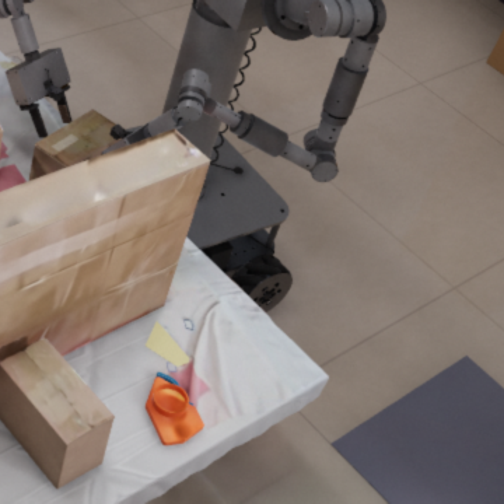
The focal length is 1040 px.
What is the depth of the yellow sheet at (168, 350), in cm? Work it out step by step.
Real span ≈ 9.8 cm
Edges: (151, 333), (182, 365)
Apparent span = √((182 - 151)² + (365 - 333)²) = 45 px
Distance = focal length · real span / apparent span = 1040 · 9.8 / 45 = 226.5 cm
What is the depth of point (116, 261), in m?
2.003
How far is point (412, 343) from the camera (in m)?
3.048
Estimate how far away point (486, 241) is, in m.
3.453
